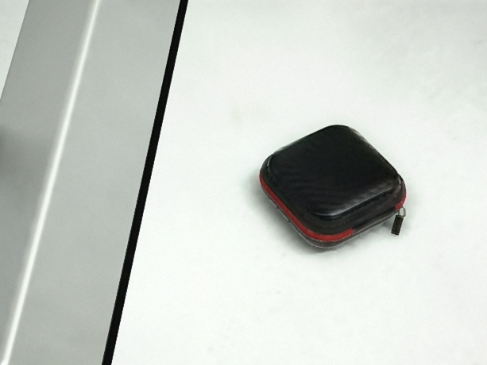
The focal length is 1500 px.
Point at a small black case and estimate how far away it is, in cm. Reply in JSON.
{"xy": [338, 197], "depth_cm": 87.2}
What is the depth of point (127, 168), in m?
0.420
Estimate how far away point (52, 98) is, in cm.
41.0
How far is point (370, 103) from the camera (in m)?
0.973
